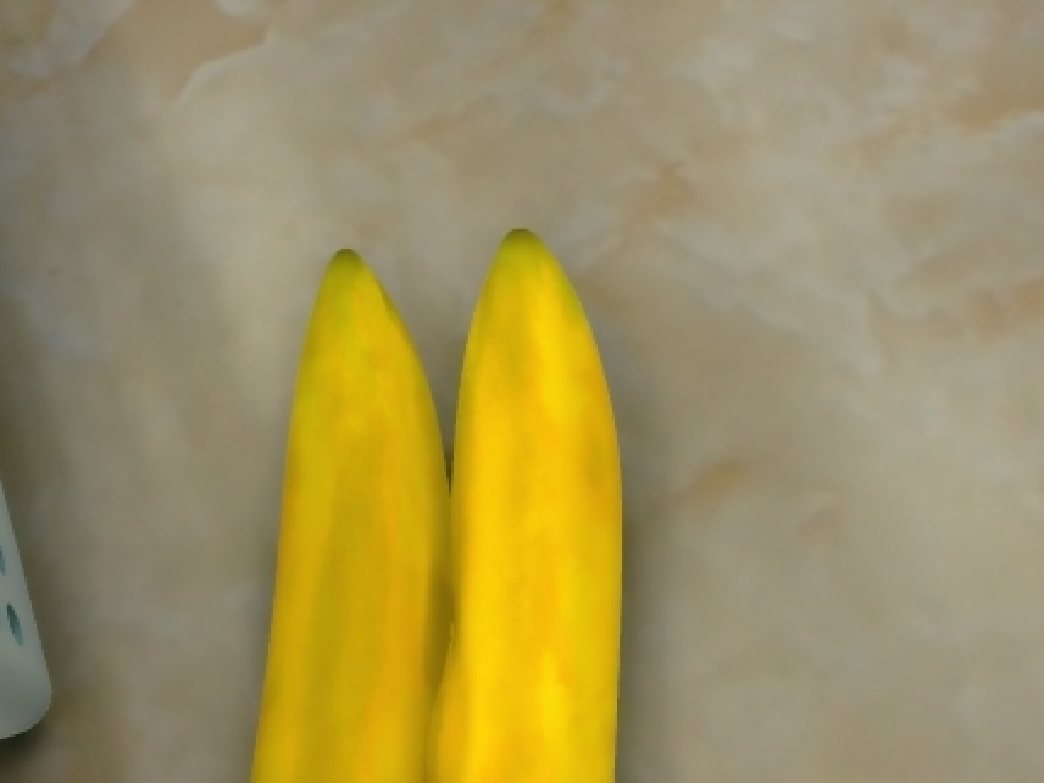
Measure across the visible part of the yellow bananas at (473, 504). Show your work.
True size ≈ 6.8 cm
Opposite edges: (283, 504), (621, 504)
Size in the image = 621 - 283 = 338 px
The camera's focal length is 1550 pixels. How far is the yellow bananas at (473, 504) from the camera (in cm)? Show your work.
Distance = focal length · true size / size in the image = 1550 · 6.8 / 338 = 31.2 cm
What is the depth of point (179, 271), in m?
0.355
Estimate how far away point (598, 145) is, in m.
0.380
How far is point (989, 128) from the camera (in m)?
0.395
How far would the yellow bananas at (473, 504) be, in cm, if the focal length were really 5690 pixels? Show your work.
Distance = focal length · true size / size in the image = 5690 · 6.8 / 338 = 114.5 cm
